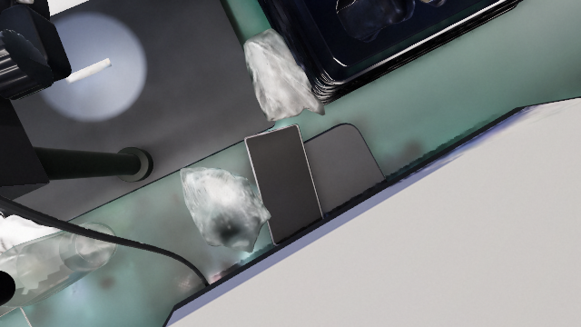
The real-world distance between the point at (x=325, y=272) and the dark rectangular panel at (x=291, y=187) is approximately one hundred eighty-six millimetres.
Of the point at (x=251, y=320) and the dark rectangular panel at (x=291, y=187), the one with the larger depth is the dark rectangular panel at (x=291, y=187).
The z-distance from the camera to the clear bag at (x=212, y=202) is three hundred ninety-three millimetres.
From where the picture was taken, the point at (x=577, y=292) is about one hundred twenty-seven millimetres away.
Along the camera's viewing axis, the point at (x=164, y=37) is four hundred twenty-seven millimetres out.
